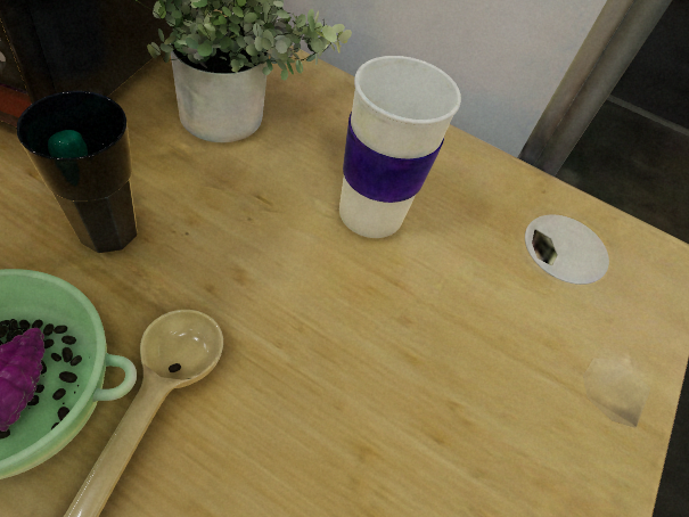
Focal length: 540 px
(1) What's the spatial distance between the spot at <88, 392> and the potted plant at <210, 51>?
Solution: about 29.7 cm
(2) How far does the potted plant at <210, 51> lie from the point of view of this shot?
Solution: about 47.2 cm
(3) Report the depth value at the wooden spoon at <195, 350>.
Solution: about 45.1 cm
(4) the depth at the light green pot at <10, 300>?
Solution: about 42.8 cm
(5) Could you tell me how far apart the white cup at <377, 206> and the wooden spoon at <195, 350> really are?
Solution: about 20.7 cm
